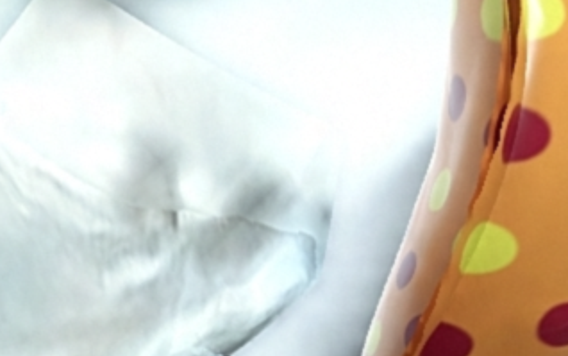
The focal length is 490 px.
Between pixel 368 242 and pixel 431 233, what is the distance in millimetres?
71

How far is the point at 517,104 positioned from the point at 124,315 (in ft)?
0.36

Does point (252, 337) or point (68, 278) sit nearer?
point (68, 278)

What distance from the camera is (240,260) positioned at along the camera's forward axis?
0.15m

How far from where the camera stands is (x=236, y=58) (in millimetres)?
165

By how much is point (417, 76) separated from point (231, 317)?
106 mm

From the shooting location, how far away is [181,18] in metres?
0.16

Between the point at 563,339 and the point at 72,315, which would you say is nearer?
the point at 563,339

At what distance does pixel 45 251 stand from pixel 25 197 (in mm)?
15

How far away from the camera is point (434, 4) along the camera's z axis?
7.20 inches

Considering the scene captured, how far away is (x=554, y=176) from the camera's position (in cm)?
7.8

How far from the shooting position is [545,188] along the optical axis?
0.258ft

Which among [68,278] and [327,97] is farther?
[327,97]

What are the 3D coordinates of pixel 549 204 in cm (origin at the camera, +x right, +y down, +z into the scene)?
(4.3, 0.5, 7.9)

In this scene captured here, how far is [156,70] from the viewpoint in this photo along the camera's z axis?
15.0 centimetres

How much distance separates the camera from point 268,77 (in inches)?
6.59

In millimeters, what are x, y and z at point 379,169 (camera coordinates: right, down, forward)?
(34, -2, 174)
